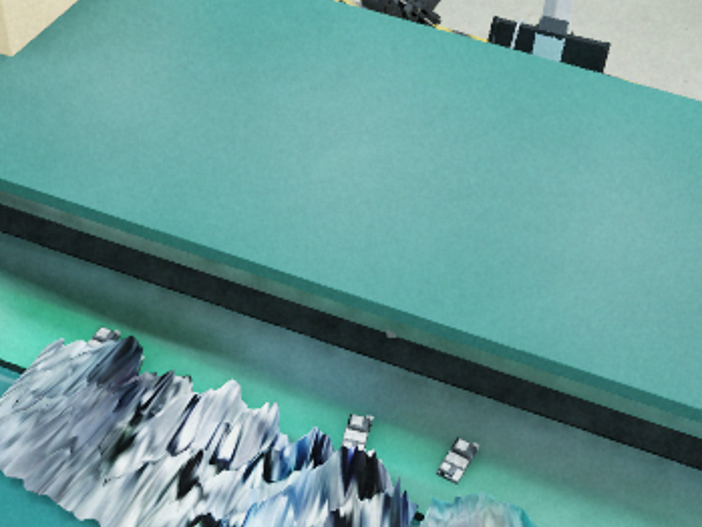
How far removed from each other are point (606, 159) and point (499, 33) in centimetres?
48.6

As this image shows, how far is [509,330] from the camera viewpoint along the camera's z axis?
4.675 feet

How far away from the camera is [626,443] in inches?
74.11

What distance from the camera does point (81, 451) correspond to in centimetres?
176.7

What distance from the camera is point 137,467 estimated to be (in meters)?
1.746

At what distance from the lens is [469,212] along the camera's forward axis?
158.4cm

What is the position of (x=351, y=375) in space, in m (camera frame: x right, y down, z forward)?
(0.001, 0.197, 1.960)

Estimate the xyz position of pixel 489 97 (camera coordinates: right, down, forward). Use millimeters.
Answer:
(228, -273, 1786)

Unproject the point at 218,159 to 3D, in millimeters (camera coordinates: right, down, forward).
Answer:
(-195, -154, 1632)

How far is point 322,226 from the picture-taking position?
154.4cm

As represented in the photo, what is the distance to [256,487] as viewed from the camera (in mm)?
1743

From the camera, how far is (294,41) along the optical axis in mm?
1866

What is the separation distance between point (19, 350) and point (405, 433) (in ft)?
2.264

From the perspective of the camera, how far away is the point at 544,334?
1.423 metres
